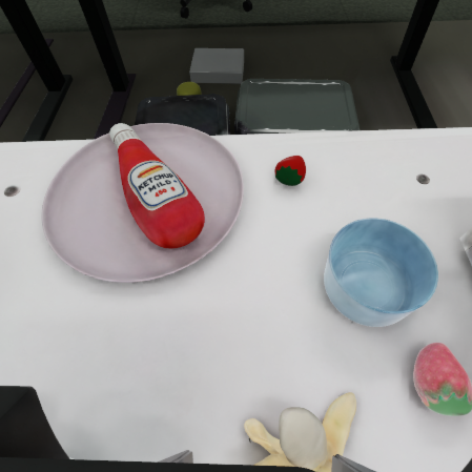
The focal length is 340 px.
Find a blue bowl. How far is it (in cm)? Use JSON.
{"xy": [403, 279], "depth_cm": 41.0}
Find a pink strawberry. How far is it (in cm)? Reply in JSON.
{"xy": [434, 383], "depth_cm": 31.2}
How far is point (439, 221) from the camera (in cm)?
46.2
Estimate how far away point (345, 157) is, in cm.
53.0
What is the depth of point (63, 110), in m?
1.49
